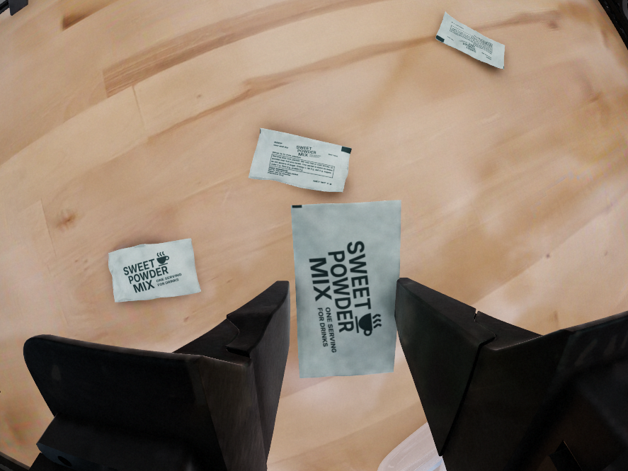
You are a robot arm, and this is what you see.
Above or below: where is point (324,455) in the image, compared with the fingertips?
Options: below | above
below
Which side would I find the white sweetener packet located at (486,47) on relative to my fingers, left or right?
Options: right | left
right
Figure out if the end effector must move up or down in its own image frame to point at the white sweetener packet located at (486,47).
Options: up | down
up
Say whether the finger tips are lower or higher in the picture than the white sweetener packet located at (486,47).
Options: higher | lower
lower
